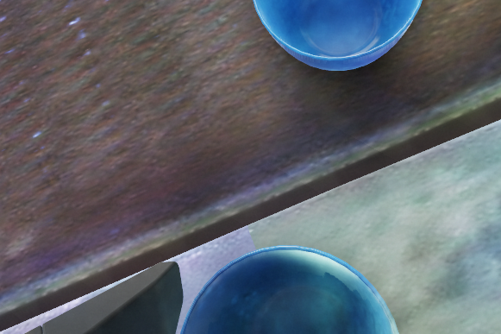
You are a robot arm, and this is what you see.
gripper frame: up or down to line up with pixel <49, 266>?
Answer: down
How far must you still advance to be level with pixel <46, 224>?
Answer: 16.1 centimetres
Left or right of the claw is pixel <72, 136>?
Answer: left
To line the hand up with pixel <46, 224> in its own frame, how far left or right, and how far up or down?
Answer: left by 17.2 centimetres, down by 5.8 centimetres
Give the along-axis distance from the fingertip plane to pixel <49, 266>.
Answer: 15.1 centimetres
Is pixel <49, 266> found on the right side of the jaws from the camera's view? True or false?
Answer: false
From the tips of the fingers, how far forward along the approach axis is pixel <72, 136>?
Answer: 18.2 centimetres
